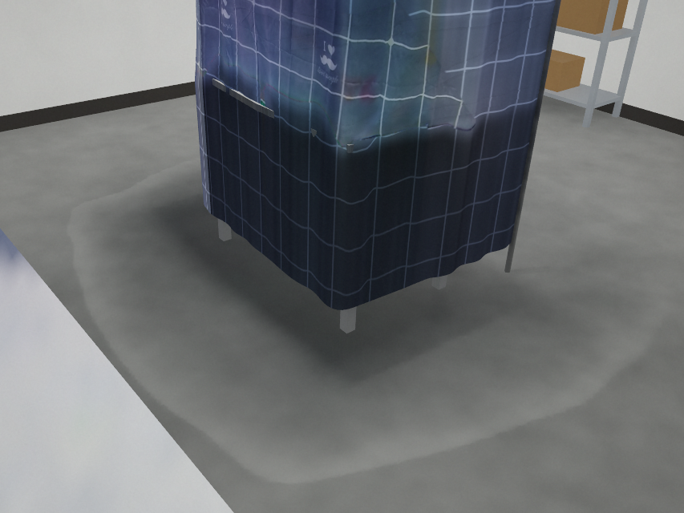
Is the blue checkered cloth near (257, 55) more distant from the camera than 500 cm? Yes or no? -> no
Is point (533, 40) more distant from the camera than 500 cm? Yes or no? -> no
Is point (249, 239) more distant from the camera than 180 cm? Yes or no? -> yes
